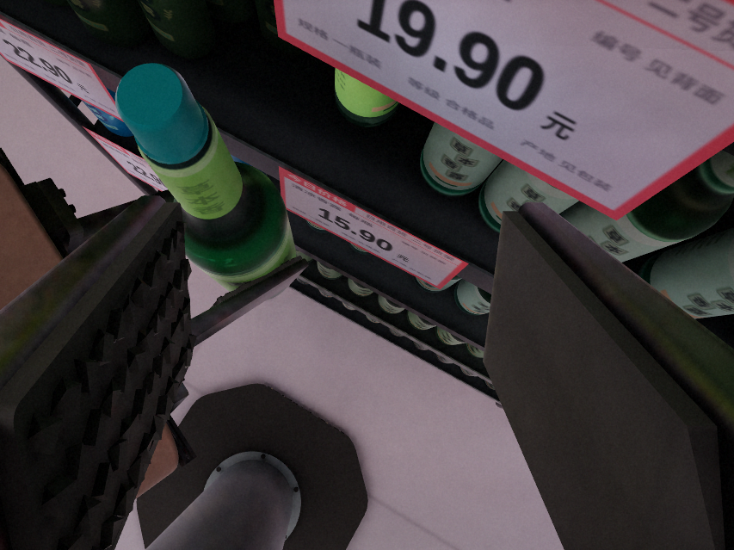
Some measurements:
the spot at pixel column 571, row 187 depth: 224 millimetres
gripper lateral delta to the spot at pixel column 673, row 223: right 165 millimetres
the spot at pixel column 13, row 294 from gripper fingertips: 173 millimetres
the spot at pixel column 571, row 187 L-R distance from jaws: right 86 millimetres
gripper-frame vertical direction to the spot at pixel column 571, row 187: down
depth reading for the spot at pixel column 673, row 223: 300 millimetres
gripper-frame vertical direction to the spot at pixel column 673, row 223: down
